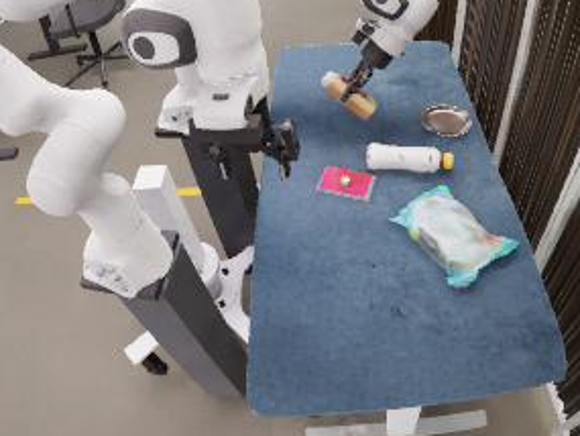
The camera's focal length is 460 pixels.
How far is the white bottle at column 387, row 155 from where the picture was taken?
Answer: 41.9 inches or so.
Am I right that the surface at column 139, row 25 is closer to the camera than the flat red rectangle at column 361, row 188, or not? (Y/N)
Answer: Y.
Find the distance between the surface at column 176, row 349 and the camera.
Answer: The camera is 48.5 inches from the surface at column 176, row 349.
Does the surface at column 216, row 386 or the surface at column 432, row 245 sit farther from the camera?
Answer: The surface at column 216, row 386, by depth.
Which of these two is further from the camera: the surface at column 465, row 286, the surface at column 212, row 137?
Answer: The surface at column 465, row 286, by depth.
How far would I have to move to get from the flat red rectangle at column 361, row 188 to the white bottle at column 387, row 155 in a straight line?
Answer: Roughly 3.9 inches in a straight line.
If I'm looking through this camera, how far away is the surface at column 222, row 219?
Answer: 62.1 inches from the camera.
